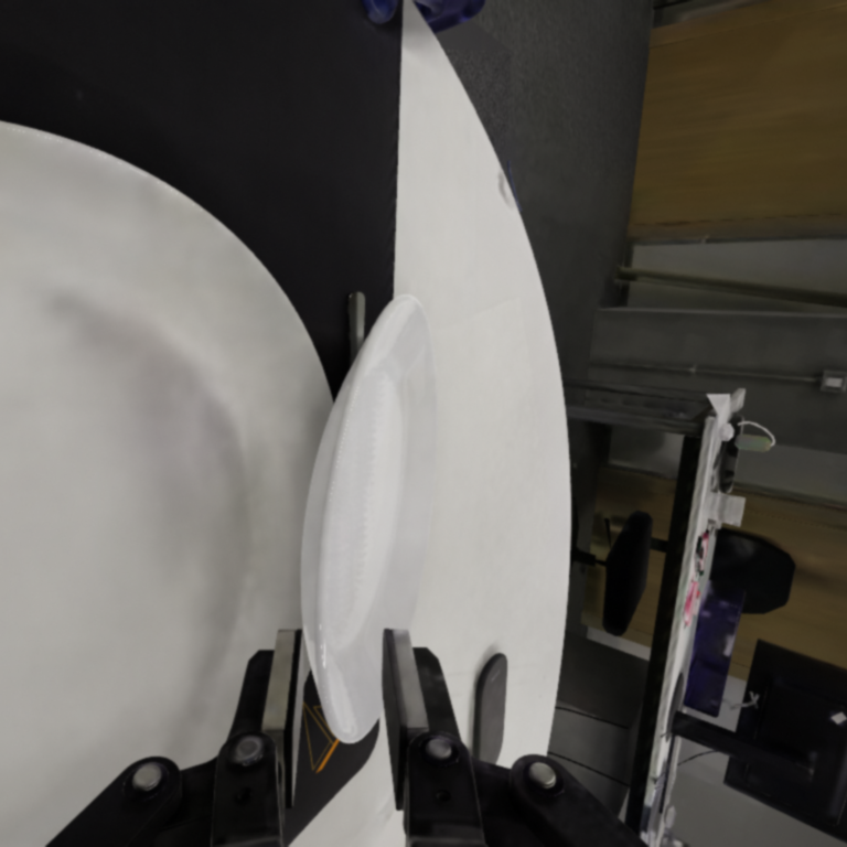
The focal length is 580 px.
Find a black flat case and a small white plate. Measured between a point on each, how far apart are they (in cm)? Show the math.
Black flat case: at (489, 749), depth ≈ 50.7 cm
Small white plate: at (381, 387), depth ≈ 26.6 cm
Gap across the image ≈ 32.2 cm
Depth gap = 50.7 - 26.6 = 24.1 cm
Total distance = √(gap across the image² + depth gap²) = √(32.2² + 24.1²) = 40.2 cm
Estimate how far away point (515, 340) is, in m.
0.436
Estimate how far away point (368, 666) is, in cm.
27.6
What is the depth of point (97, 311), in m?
0.164
